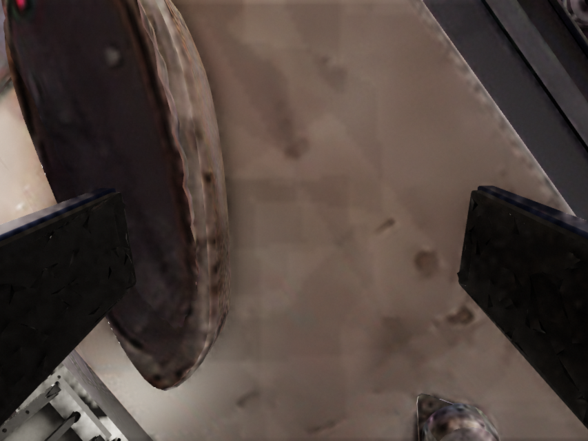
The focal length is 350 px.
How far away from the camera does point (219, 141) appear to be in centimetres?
13.7

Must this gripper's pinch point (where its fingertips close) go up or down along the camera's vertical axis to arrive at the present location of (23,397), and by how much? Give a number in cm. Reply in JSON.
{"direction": "down", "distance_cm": 2.4}

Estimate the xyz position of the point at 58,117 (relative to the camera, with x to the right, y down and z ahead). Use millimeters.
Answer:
(-79, -34, 117)

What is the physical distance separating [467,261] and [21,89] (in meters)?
0.149

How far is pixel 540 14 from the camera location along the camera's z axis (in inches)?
5.95

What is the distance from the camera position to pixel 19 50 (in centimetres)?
11.4

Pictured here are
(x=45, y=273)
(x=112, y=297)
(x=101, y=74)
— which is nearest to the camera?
(x=45, y=273)

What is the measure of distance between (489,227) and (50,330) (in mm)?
88

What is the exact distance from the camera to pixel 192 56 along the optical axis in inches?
4.83

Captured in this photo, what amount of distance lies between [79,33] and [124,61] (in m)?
0.016

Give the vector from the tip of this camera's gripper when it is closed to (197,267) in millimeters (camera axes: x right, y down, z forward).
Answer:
(-34, 12, 31)

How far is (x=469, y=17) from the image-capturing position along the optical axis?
147 mm

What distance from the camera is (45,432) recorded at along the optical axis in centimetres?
59.3

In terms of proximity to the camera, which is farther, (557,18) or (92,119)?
(557,18)

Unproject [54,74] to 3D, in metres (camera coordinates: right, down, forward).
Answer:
(-0.076, -0.046, 0.111)

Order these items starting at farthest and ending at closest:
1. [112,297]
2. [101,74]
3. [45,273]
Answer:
[101,74], [112,297], [45,273]

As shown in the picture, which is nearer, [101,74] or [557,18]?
[101,74]

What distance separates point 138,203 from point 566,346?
0.116 metres

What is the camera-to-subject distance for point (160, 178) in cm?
11.2

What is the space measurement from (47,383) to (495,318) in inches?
33.02

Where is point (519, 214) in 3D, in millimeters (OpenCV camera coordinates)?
(42, -1, 65)

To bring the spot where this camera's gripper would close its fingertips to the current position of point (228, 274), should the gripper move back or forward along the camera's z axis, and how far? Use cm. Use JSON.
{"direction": "forward", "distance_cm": 5.1}

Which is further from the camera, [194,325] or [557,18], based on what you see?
[557,18]

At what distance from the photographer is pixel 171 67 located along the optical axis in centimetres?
11.4

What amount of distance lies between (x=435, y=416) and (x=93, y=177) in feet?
0.532

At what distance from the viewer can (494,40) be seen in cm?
14.7

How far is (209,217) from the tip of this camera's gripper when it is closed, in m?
0.044
